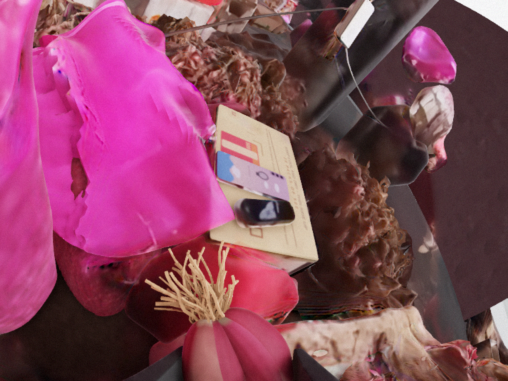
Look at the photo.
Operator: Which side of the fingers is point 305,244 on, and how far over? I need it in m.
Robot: 0.106 meters to the right.
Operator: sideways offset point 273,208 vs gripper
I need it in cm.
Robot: 3.9 centimeters to the right.
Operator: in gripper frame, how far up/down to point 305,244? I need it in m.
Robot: 0.073 meters down.
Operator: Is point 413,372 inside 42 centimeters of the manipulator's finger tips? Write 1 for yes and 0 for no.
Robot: 1
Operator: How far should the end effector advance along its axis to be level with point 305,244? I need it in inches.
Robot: Approximately 14.8 inches.
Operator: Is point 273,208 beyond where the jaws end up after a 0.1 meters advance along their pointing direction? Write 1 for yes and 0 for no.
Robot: 1
